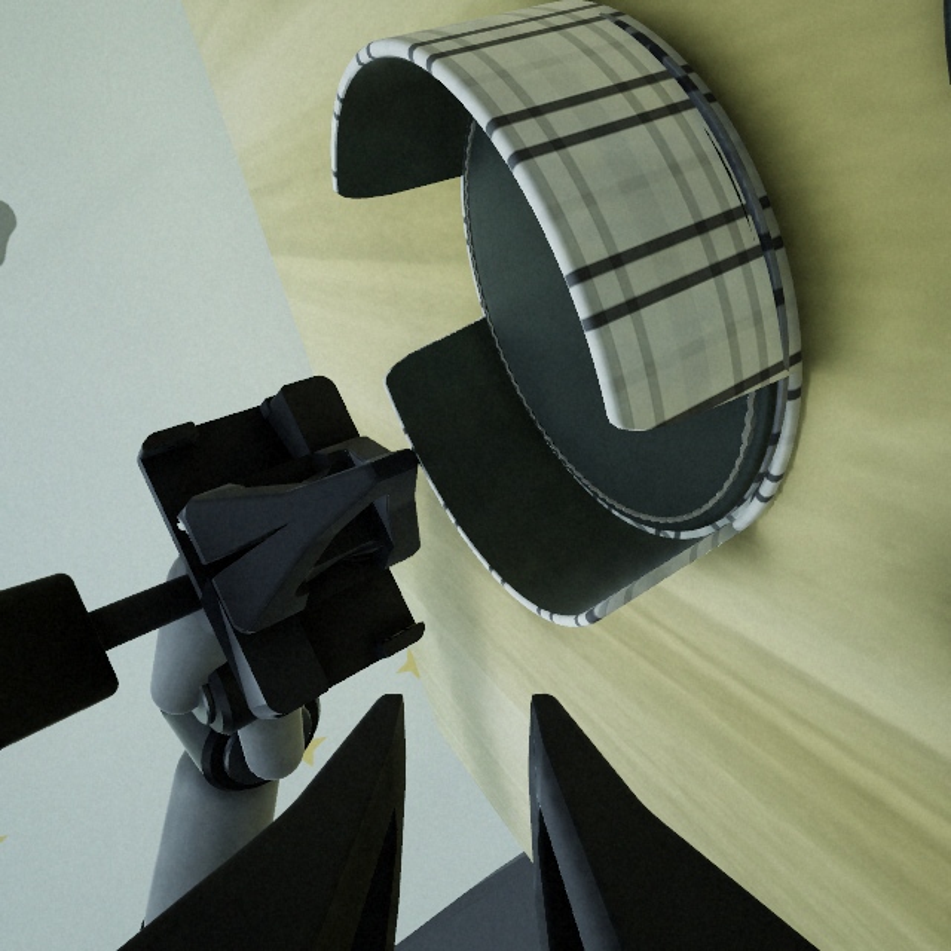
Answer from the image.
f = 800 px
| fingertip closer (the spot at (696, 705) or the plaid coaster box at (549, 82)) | The plaid coaster box at (549, 82). |
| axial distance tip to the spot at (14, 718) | 8.5 cm. |
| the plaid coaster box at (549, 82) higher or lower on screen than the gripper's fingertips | Higher. |
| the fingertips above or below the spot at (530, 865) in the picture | Above. |
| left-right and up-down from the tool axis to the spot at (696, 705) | Right 5.9 cm / down 6.1 cm. |
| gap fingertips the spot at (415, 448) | 10.7 cm. |
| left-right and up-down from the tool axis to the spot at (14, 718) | Left 12.4 cm / down 7.3 cm. |
